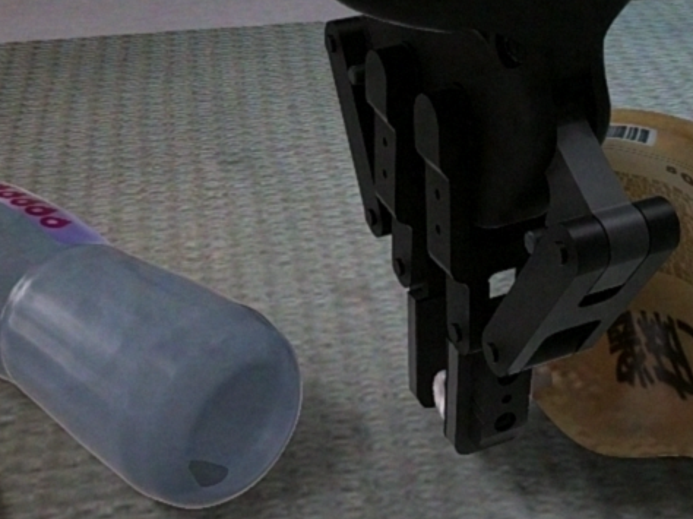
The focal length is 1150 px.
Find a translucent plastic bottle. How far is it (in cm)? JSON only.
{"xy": [144, 331], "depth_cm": 30.1}
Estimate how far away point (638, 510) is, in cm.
32.5
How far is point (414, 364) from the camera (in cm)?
32.2
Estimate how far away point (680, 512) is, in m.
0.33
